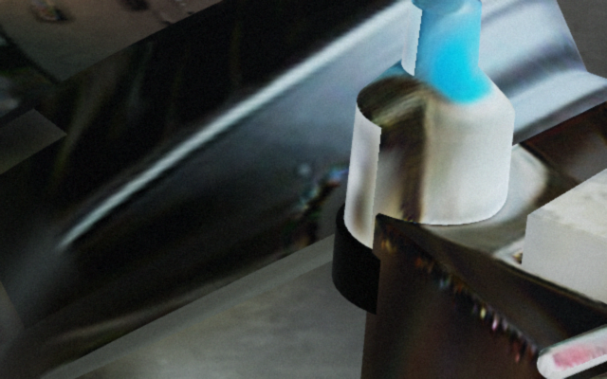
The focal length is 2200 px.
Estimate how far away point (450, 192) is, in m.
0.68
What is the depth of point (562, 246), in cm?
64.7
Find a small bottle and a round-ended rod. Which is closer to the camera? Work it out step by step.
Small bottle: pixel (454, 158), depth ≈ 67.3 cm
Round-ended rod: pixel (578, 353), depth ≈ 55.5 cm
Compare the depths: 55.5 < 67.3
Closer: round-ended rod
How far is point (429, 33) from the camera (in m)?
0.67
